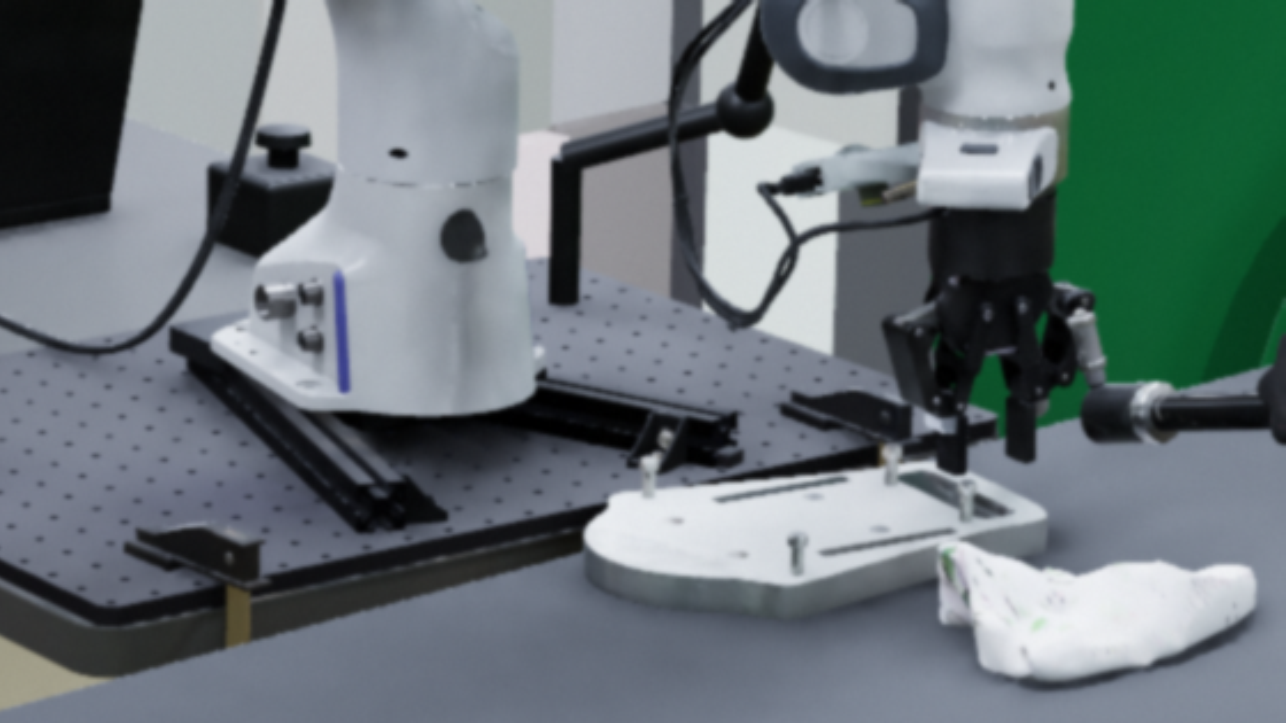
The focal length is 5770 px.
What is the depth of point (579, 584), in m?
3.341
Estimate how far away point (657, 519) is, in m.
3.388
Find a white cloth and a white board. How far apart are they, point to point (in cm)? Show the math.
White cloth: pixel (1151, 597), depth ≈ 323.2 cm
White board: pixel (738, 542), depth ≈ 335.0 cm
Offset across the image ≈ 22.7 cm
Depth offset = 335.0 − 323.2 = 11.8 cm
Straight-line distance = √(offset across the image² + depth offset²) = √(22.7² + 11.8²) = 25.6 cm
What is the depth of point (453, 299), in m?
3.490
